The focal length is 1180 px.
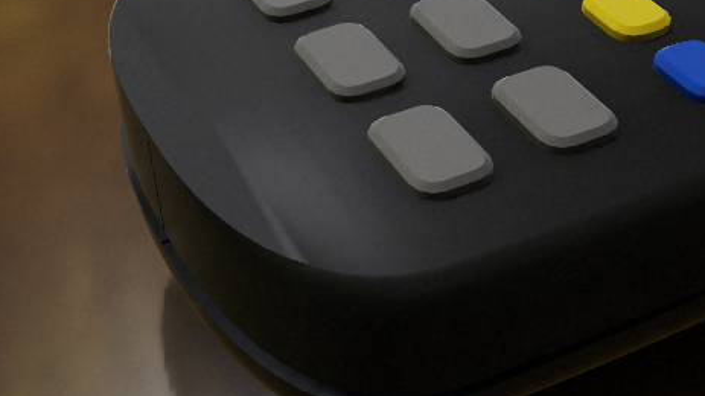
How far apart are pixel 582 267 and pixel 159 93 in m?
0.037

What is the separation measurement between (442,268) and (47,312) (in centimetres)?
5.4

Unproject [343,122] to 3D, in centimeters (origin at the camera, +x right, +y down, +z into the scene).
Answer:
(-0.1, -0.6, 9.2)

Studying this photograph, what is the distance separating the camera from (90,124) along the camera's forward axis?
143mm

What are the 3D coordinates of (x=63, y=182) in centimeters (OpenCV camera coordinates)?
(-3.3, -0.2, 13.5)

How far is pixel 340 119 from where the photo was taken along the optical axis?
0.304 ft

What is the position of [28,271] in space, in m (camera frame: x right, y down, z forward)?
(-0.034, 0.008, 0.124)

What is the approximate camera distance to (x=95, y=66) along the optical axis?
0.499 ft

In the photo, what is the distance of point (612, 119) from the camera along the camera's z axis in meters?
0.090

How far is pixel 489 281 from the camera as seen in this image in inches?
3.16

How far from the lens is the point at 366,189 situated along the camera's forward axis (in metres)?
0.086

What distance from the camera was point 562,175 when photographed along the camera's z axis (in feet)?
0.285

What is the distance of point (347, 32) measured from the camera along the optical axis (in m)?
0.100

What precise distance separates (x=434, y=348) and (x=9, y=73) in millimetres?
91

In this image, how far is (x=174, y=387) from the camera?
110 millimetres

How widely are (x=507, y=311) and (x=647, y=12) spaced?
3.3 cm
